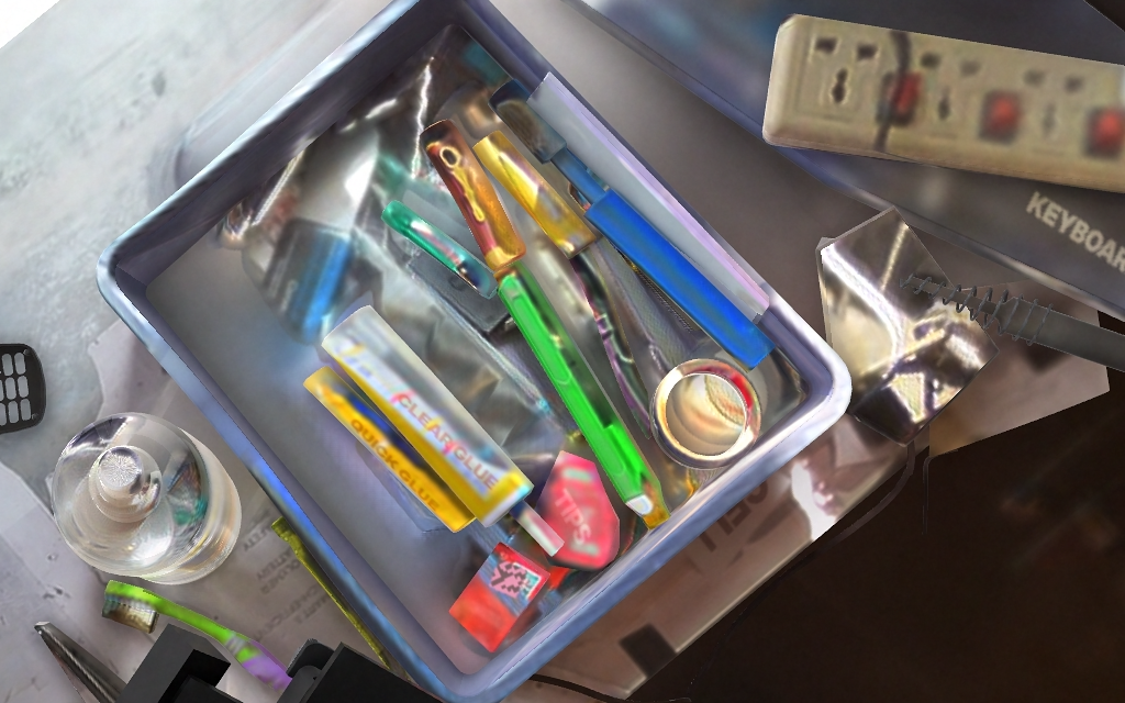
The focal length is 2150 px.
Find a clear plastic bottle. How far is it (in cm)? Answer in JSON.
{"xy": [175, 544], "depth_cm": 95.7}
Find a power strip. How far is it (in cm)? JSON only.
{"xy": [843, 97], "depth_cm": 104.9}
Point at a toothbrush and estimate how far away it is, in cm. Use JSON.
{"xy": [265, 667], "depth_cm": 107.5}
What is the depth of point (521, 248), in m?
1.08
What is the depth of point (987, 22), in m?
1.08
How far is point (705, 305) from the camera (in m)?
1.07
